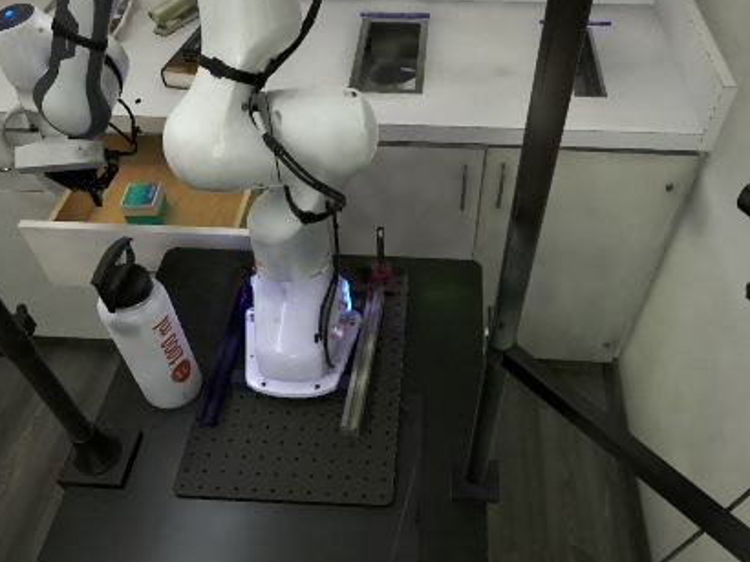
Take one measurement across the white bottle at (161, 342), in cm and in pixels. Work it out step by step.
Real span ≈ 8.8 cm
Endpoints: (123, 358), (184, 333)
Apparent span = √((184 - 123)² + (358 - 333)²) = 66 px
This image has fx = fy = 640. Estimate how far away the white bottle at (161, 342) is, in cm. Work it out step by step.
Distance = focal length × real span / apparent span = 640 × 8.8 / 66 = 85.3 cm
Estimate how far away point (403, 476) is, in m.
0.909
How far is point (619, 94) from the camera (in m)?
1.390
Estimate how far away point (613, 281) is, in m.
1.640
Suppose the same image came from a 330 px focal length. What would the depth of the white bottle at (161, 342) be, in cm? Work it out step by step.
Distance = focal length × real span / apparent span = 330 × 8.8 / 66 = 44.0 cm
